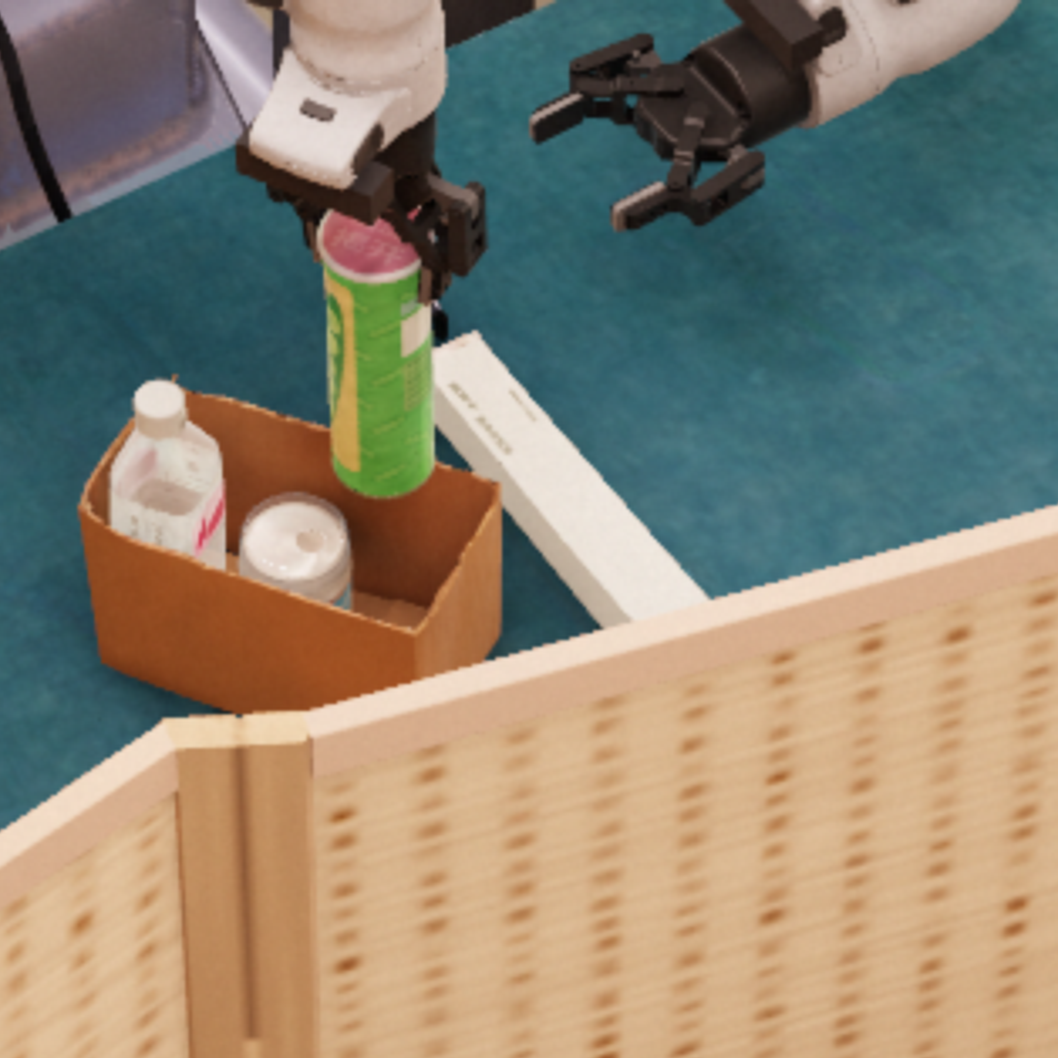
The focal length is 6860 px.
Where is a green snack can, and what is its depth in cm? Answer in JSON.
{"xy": [372, 345], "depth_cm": 409.0}
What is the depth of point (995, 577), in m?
3.121
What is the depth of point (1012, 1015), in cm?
341.0
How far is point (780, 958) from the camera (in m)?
3.305
